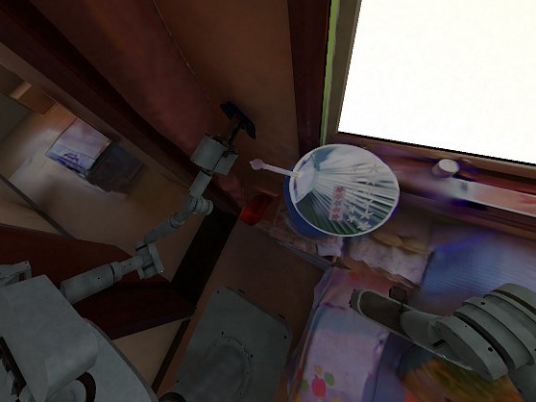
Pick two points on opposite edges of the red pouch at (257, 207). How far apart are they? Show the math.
Real span ~ 21.1 cm
Opposite edges: (246, 223), (266, 195)
Span in the image = sqrt((266 - 246)**2 + (223 - 195)**2) = 34 px
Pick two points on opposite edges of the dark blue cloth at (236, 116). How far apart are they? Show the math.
Real span ~ 14.9 cm
Opposite edges: (223, 103), (256, 136)
Span in the image = sqrt((256 - 223)**2 + (136 - 103)**2) = 47 px
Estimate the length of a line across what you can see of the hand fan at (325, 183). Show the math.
Real span ~ 26.6 cm
Opposite edges: (318, 147), (336, 235)
Span in the image = sqrt((336 - 318)**2 + (235 - 147)**2) = 90 px
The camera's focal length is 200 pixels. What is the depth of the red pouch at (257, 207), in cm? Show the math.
Distance = focal length * real span / span in the image = 200 * 21.1 / 34 = 124.1 cm
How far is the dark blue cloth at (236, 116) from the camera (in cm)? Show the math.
Distance = focal length * real span / span in the image = 200 * 14.9 / 47 = 63.4 cm
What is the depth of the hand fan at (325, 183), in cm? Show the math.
Distance = focal length * real span / span in the image = 200 * 26.6 / 90 = 59.1 cm
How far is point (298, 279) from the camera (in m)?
1.429
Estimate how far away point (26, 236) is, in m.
1.282
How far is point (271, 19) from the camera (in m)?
0.373
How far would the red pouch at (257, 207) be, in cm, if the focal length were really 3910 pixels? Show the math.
Distance = focal length * real span / span in the image = 3910 * 21.1 / 34 = 2426.5 cm
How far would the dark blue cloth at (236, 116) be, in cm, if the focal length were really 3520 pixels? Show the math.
Distance = focal length * real span / span in the image = 3520 * 14.9 / 47 = 1115.9 cm
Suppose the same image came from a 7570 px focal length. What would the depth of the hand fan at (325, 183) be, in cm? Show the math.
Distance = focal length * real span / span in the image = 7570 * 26.6 / 90 = 2237.4 cm
